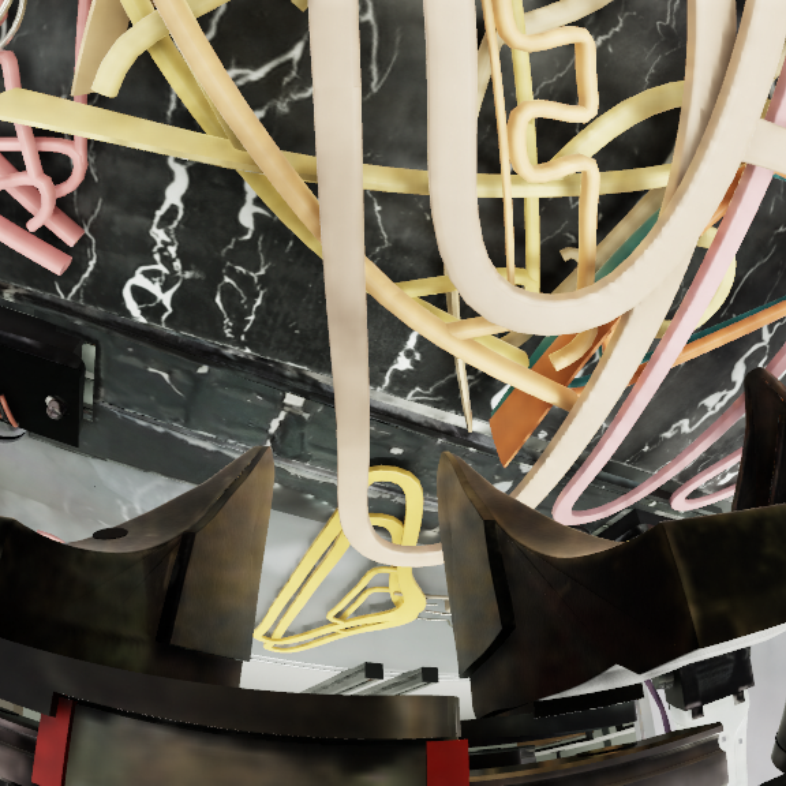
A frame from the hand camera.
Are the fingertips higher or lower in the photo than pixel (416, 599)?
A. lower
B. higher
B
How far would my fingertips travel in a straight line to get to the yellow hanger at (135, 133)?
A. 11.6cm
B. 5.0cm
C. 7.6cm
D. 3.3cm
A
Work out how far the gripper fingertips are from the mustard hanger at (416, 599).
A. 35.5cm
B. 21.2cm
A
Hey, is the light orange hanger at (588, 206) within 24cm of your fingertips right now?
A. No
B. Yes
B
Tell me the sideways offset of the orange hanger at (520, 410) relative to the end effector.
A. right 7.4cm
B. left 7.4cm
A
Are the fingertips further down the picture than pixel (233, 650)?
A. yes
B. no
B
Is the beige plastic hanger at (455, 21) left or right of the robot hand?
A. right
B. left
A
